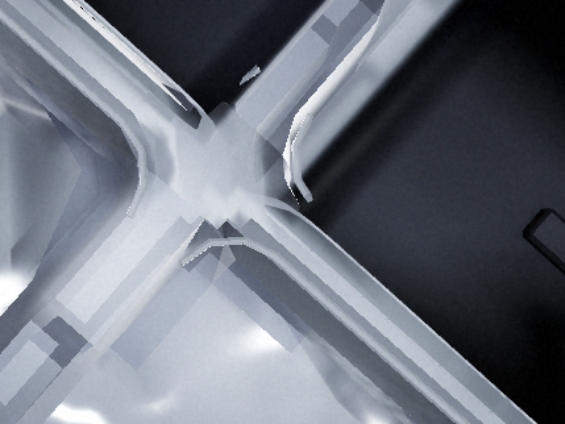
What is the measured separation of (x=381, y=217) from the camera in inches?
5.79

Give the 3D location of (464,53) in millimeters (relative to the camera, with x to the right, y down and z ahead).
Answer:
(19, -16, 149)

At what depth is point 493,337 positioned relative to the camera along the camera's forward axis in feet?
0.489

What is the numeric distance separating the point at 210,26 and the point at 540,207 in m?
0.039

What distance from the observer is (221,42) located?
144 millimetres

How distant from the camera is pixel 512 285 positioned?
149mm

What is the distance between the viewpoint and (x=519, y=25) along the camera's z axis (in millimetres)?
149

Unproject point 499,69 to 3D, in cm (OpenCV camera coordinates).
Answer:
(2.2, -1.5, 14.9)

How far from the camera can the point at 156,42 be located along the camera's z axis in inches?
5.62

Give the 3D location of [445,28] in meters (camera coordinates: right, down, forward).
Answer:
(0.017, -0.019, 0.151)

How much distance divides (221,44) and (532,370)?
47 millimetres

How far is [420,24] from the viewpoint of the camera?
0.158 m

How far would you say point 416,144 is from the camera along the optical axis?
148 millimetres

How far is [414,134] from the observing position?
14.8 cm
